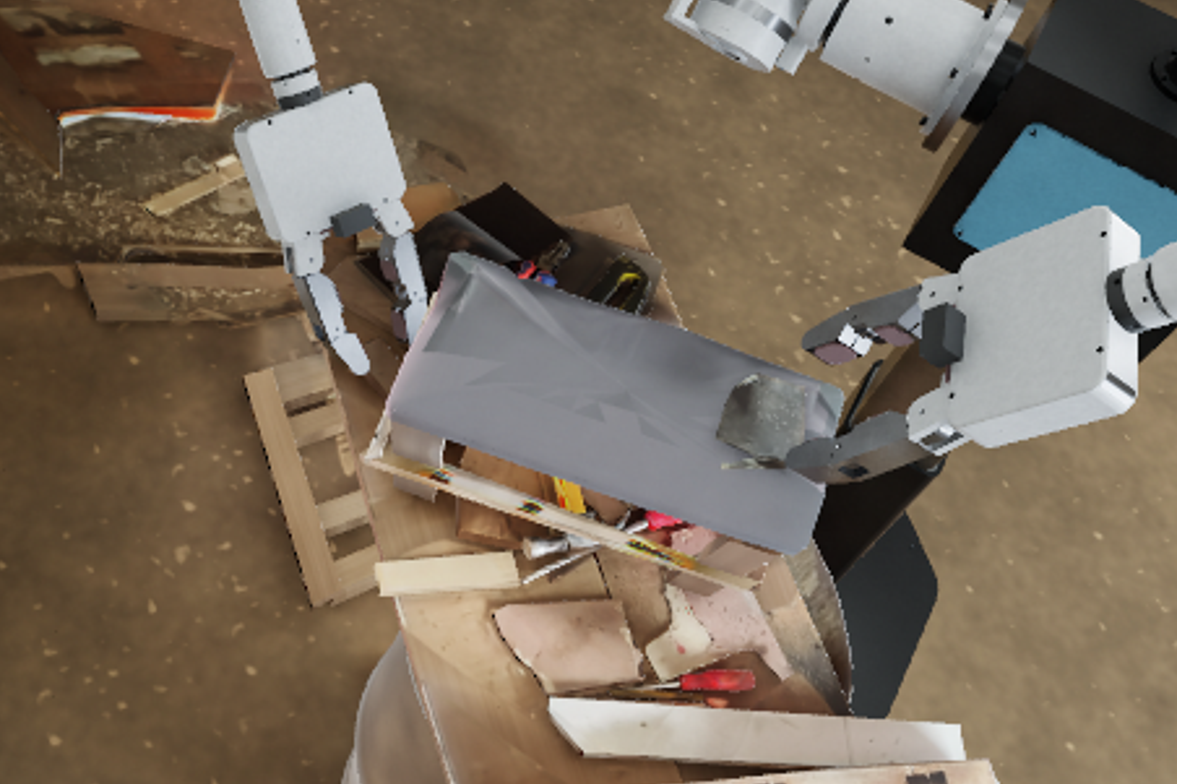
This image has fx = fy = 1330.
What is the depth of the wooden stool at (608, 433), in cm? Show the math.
True span ≈ 39.3 cm
Edge pixels: (403, 361), (819, 507)
Span in pixels = √((819 − 403)² + (507 − 361)²) = 441 px
Distance = focal length × true span ÷ span in pixels = 1330 × 39.3 ÷ 441 = 118.5 cm
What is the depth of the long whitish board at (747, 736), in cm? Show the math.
True span ≈ 43.9 cm
Edge pixels: (555, 726), (963, 749)
Span in pixels = √((963 − 555)² + (749 − 726)²) = 409 px
Distance = focal length × true span ÷ span in pixels = 1330 × 43.9 ÷ 409 = 142.8 cm
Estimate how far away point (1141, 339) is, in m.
1.42
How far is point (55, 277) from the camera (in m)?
2.64
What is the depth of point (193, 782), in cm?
218.7
